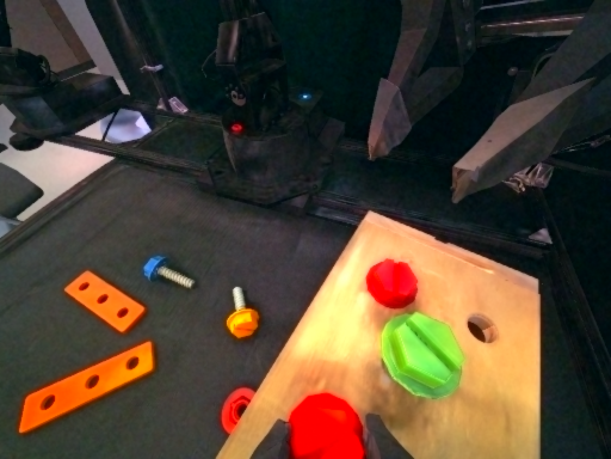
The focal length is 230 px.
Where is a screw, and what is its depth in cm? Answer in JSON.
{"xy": [384, 277], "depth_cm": 14.9}
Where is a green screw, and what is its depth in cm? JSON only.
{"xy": [426, 341], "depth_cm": 9.9}
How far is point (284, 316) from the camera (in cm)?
27.3
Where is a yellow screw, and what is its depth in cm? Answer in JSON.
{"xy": [242, 326], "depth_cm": 24.1}
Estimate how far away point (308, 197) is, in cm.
35.0
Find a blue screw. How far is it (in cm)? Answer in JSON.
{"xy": [156, 270], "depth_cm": 28.6}
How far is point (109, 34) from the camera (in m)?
0.559
